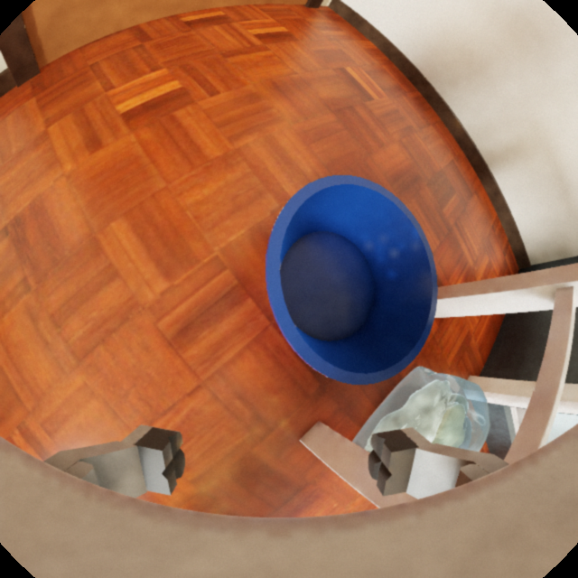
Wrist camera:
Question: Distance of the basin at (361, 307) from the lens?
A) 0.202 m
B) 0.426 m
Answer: B)

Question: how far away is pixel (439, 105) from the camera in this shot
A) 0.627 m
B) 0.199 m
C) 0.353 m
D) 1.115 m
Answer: A)

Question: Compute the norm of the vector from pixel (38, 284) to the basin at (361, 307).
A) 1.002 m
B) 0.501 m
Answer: B)

